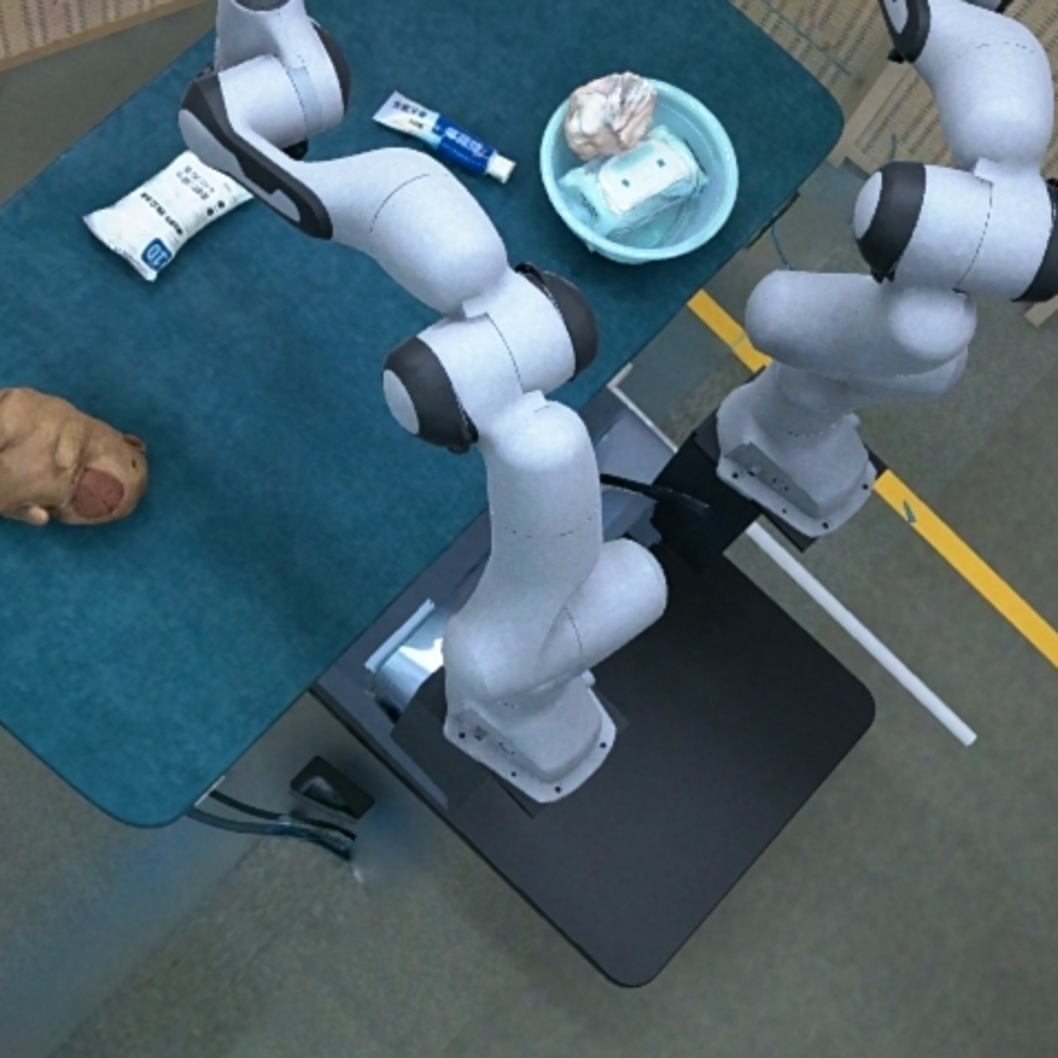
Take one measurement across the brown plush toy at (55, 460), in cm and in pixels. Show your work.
True span: about 15.0 cm
Opposite edges: (45, 524), (65, 399)
Span in the image = sqrt((65 - 45)^2 + (524 - 399)^2) = 127 px
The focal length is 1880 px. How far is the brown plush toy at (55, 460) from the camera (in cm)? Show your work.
Distance from the camera = focal length * true span / span in the image = 1880 * 15.0 / 127 = 222.0 cm
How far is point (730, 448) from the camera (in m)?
2.406
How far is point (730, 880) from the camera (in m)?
2.853
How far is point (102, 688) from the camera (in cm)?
224.2
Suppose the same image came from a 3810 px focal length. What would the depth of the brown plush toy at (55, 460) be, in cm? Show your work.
Distance from the camera = focal length * true span / span in the image = 3810 * 15.0 / 127 = 450.0 cm
